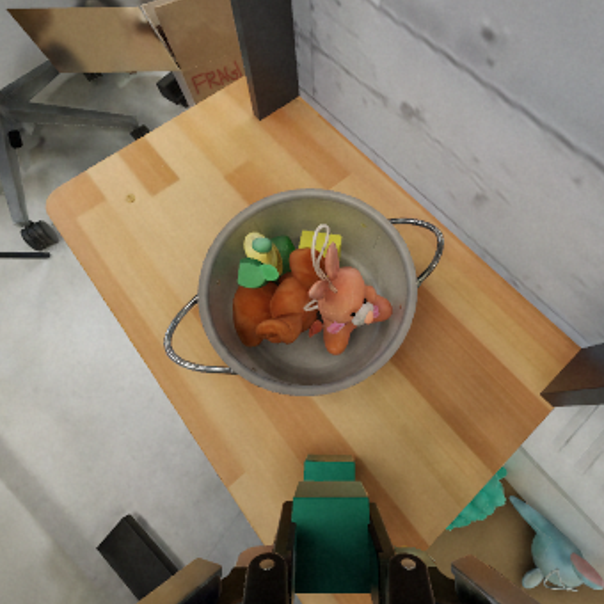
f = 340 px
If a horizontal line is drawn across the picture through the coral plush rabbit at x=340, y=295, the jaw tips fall below it.
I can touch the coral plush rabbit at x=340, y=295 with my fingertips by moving 1 cm right, 10 cm up and 4 cm forward.
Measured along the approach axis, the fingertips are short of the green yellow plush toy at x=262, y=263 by 6 cm.
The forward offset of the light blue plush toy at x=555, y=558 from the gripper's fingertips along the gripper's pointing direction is 14 cm.
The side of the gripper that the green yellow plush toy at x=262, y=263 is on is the left.
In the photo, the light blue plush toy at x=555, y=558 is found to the right of the gripper.
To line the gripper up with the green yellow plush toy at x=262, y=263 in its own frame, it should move 4 cm left and 13 cm up.
